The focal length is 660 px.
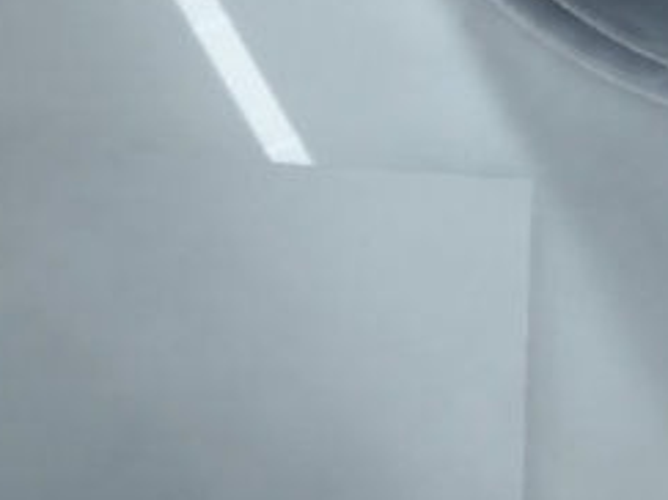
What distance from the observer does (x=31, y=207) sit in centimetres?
12.7

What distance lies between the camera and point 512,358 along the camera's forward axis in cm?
12.1

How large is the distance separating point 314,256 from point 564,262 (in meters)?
0.049

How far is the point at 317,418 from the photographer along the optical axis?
123 millimetres

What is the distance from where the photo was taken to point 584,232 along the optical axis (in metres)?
0.129

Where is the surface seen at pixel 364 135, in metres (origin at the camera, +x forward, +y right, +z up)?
(0.129, 0.007, 0.022)

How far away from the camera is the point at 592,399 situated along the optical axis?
0.127m

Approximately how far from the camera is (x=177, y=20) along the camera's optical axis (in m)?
0.130

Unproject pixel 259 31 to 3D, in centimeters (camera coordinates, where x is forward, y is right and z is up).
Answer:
(13.0, -1.1, 4.0)

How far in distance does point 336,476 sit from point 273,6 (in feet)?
0.283

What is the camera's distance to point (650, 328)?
0.128 m

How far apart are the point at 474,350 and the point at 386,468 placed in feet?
0.086

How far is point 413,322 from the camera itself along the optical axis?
12.4 cm

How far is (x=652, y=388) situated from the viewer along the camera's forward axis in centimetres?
12.7

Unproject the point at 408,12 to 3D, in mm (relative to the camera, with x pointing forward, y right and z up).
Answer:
(132, 16, 47)
